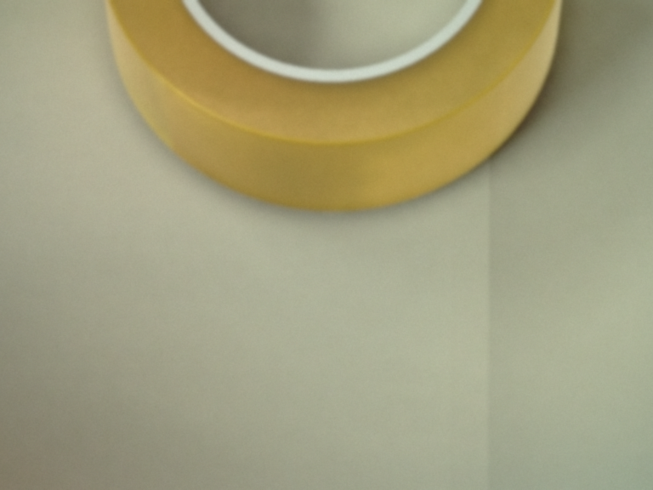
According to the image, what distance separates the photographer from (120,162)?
81.0 cm

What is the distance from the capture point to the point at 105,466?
0.78 m

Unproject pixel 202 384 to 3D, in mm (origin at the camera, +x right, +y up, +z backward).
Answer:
(-29, -33, -789)

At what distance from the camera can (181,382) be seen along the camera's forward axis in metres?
0.79

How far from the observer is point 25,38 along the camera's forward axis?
0.82m

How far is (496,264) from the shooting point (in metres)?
0.80

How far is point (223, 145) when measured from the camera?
783 millimetres

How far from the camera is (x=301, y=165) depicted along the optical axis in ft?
2.56

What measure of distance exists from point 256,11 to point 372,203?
2.40 inches

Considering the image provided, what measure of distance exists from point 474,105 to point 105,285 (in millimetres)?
101

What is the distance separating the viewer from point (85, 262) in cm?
80.1

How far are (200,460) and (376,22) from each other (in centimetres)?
12.2

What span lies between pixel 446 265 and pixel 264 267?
0.04 m

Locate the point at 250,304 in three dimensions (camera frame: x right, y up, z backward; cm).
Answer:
(-1.8, -1.4, -79.6)

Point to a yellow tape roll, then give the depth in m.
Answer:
(255,122), 0.769 m
